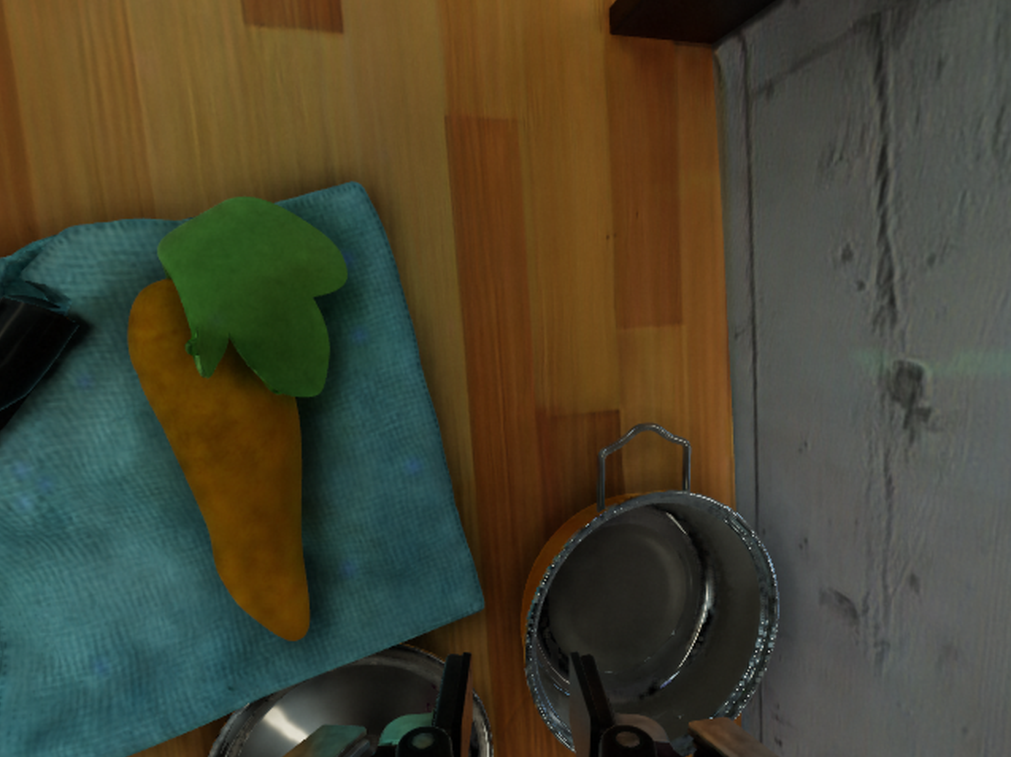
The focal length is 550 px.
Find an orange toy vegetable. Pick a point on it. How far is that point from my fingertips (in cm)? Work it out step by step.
Where the fingertips would meet: pixel (520, 683), depth ≈ 16.6 cm
Orange toy vegetable: pixel (248, 284), depth ≈ 13.4 cm
Forward = object depth - fingertip depth = 13.4 - 16.6 = -3.2 cm
Right of the fingertips ≈ -6.7 cm
Down from the fingertips ≈ -11.1 cm
Straight-line distance = √(forward² + right² + down²) = √((-3.2)² + (-6.7)² + (-11.1)²) = 13.4 cm
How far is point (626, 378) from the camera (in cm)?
21.3
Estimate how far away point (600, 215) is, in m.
0.205
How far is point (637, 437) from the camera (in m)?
0.217
